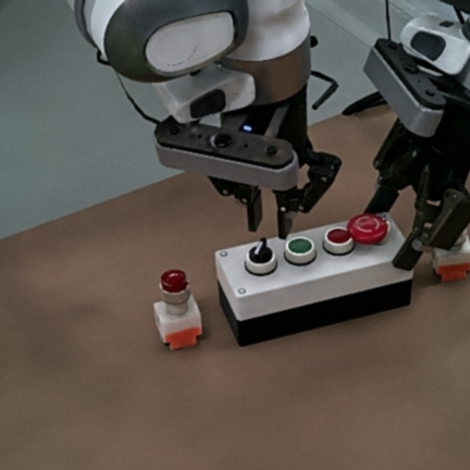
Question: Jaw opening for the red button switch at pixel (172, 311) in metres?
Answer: about 0.04 m

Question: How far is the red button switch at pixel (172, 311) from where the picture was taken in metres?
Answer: about 1.27 m

